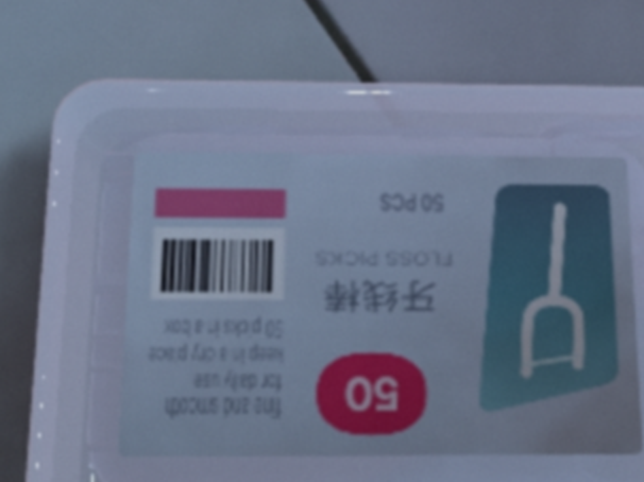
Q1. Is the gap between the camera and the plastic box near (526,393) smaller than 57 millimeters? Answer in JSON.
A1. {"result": false}

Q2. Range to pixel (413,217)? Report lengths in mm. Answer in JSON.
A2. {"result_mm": 113}

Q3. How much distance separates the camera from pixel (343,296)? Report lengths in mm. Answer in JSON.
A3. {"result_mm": 111}

